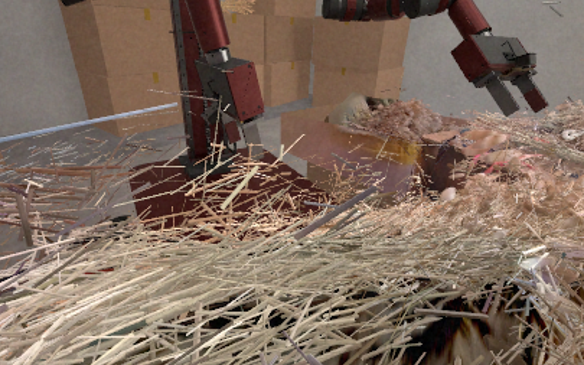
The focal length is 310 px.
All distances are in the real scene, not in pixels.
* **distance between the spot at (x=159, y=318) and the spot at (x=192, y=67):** 0.91 meters
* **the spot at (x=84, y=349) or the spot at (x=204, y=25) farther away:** the spot at (x=204, y=25)
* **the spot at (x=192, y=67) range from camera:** 0.95 meters
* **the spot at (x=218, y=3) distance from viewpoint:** 0.42 meters
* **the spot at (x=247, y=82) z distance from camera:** 0.43 meters
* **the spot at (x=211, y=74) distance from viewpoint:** 0.47 meters
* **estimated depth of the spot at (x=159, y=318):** 0.20 meters
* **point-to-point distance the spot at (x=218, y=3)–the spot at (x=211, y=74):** 0.10 meters
